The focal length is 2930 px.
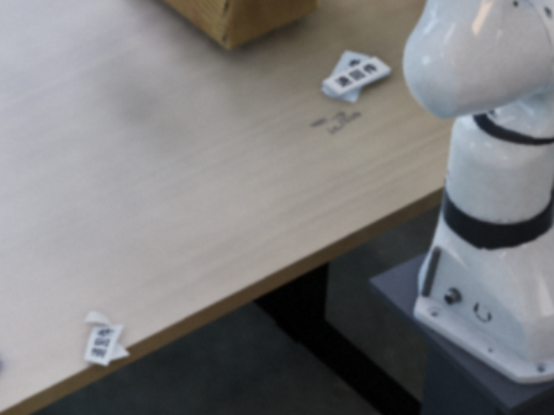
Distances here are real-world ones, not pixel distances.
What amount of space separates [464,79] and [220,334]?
1.375 metres

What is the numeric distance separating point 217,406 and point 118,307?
966 mm

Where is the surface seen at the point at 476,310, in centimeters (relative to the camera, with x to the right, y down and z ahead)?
(20.9, 10.9, 309.0)

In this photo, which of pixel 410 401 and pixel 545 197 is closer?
pixel 545 197

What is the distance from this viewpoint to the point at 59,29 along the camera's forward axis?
11.428 feet

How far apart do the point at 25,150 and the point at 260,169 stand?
266 mm

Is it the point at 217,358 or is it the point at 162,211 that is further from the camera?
the point at 217,358

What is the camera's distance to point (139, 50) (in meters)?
3.462

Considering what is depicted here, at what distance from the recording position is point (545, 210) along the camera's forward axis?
3.059 m

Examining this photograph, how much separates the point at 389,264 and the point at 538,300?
1.269 metres

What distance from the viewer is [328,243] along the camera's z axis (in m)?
3.219

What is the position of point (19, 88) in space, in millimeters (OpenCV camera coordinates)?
(-299, -139, 3396)

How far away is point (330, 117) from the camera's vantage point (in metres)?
3.385

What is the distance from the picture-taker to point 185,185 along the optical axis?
129.13 inches

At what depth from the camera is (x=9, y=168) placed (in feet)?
10.782

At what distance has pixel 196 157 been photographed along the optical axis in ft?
10.884
